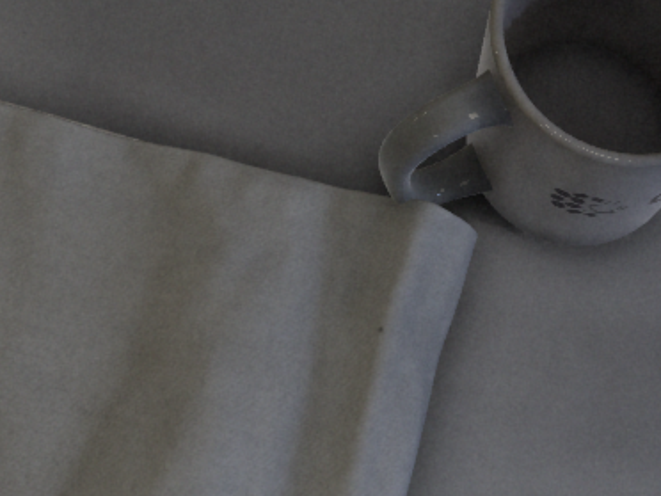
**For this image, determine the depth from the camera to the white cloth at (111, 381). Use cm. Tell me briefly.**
It's 34.4 cm away.

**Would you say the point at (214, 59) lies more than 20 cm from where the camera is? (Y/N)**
Y.

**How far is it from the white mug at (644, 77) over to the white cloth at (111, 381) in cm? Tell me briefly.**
Somewhere around 21.9 cm.

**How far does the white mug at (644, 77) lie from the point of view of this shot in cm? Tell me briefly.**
I'd say 37.3 cm.

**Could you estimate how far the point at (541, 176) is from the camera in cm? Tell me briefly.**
30.6 cm or so.

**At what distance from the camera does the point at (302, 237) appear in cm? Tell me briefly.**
Roughly 34.6 cm.

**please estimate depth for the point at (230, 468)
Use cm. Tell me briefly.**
32.1 cm, roughly.

